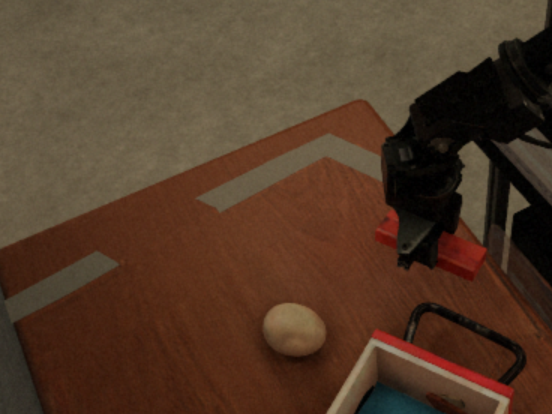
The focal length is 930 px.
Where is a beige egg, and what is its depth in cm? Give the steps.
Pixel: (288, 339)
Edge pixels: (262, 330), (325, 330)
Size in pixels = 325 - 262 = 63 px
True size: about 5.3 cm
Depth = focal length * true size / size in pixels = 930 * 5.3 / 63 = 78.2 cm
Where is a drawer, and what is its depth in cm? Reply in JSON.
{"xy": [384, 351], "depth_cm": 70.1}
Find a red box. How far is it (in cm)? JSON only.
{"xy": [461, 252], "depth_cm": 78.0}
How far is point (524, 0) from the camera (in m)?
2.17
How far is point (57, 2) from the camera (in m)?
2.22
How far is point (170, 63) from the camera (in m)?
2.06
